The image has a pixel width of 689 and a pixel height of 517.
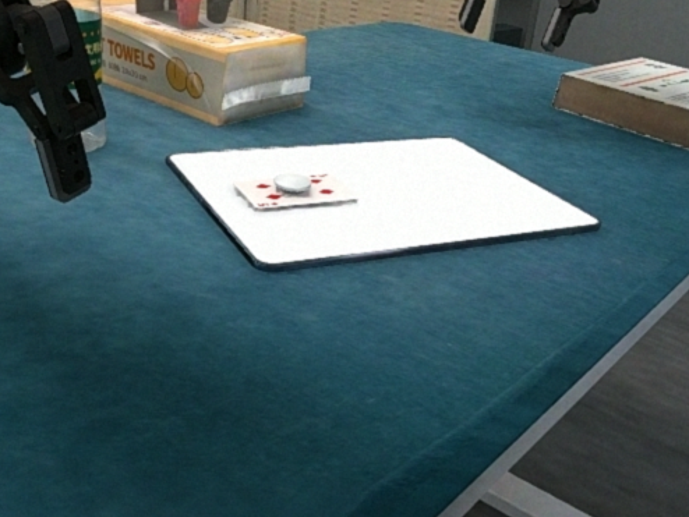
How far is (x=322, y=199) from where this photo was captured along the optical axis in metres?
0.63

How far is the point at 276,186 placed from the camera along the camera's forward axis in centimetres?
63.0

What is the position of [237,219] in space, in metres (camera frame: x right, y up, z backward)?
(-0.076, 0.028, -0.590)

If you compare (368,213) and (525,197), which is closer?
(368,213)

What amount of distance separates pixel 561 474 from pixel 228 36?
1.05m

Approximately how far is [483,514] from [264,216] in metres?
0.96

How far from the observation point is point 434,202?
658 millimetres

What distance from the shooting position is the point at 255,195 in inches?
24.51

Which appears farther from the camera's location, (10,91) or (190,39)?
(190,39)

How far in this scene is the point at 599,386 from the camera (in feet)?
5.84

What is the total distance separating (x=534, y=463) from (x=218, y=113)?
1014 mm

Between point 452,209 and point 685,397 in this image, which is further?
point 685,397

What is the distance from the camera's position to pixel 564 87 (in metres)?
0.98

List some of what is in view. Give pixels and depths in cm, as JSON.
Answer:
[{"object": "white board", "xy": [444, 187], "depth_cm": 69.2}, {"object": "playing card", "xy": [261, 191], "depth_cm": 63.1}, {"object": "white puck", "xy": [289, 180], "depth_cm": 62.9}]

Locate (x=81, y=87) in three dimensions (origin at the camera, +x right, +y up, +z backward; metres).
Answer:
(-0.126, 0.082, -0.395)

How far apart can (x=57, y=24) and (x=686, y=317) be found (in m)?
2.03

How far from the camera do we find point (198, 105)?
80.3 centimetres

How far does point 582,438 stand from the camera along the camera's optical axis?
1.61 metres
